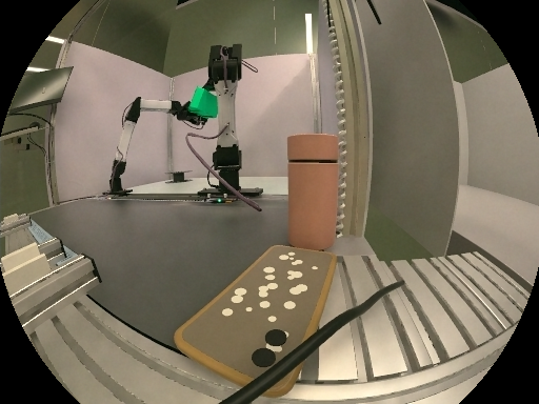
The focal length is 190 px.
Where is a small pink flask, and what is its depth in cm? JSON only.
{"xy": [317, 150], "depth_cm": 18.7}
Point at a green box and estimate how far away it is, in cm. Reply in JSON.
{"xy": [210, 100], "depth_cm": 79.7}
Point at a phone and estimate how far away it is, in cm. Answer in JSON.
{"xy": [221, 336], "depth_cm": 8.6}
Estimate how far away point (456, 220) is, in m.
0.28
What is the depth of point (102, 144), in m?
0.81
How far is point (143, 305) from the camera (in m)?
0.11
